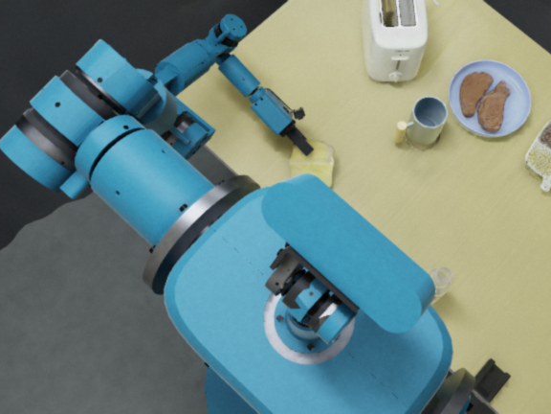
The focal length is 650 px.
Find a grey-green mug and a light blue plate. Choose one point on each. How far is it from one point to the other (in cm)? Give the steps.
Grey-green mug: at (424, 121), depth ~ 159.0 cm
Light blue plate: at (515, 112), depth ~ 162.8 cm
Offset in the image plane ~ 23.4 cm
Depth offset = 162.8 - 159.0 = 3.8 cm
Total distance = sqrt(offset in the image plane**2 + depth offset**2) = sqrt(23.4**2 + 3.8**2) = 23.7 cm
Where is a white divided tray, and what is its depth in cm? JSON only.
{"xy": [550, 151], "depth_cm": 158.4}
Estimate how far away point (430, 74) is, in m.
1.645
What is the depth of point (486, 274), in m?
1.495
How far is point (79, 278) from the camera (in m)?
2.142
